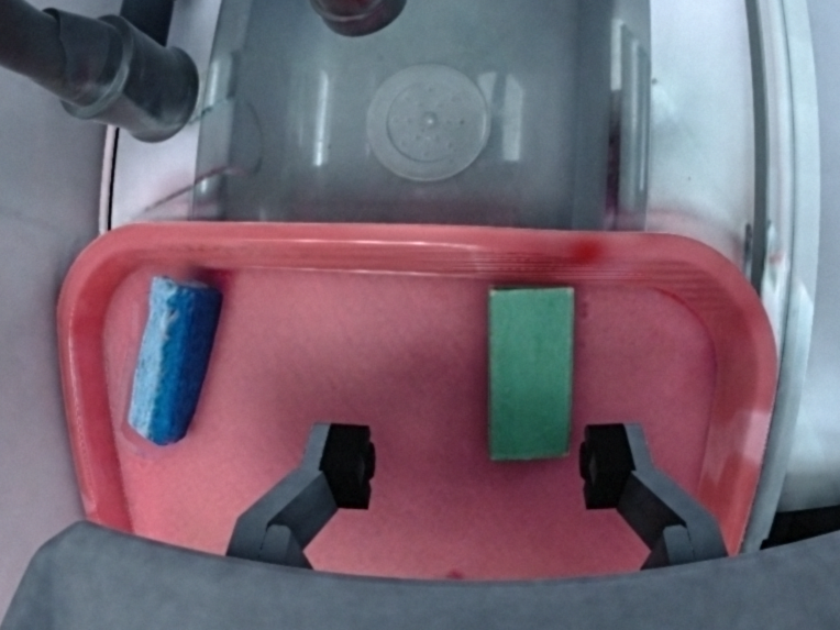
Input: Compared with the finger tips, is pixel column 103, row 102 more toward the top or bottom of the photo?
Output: top
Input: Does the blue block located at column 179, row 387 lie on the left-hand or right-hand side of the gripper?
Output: left
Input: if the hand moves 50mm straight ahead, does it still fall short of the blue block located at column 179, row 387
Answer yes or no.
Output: no
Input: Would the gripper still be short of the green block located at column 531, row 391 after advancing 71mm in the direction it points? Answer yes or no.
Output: no
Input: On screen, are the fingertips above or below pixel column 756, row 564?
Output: above
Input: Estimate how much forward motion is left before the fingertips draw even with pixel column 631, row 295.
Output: 62mm
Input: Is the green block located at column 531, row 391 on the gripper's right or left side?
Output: right
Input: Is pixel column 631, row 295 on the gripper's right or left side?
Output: right
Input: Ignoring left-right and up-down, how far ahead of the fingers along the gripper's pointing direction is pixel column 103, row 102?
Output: 60mm
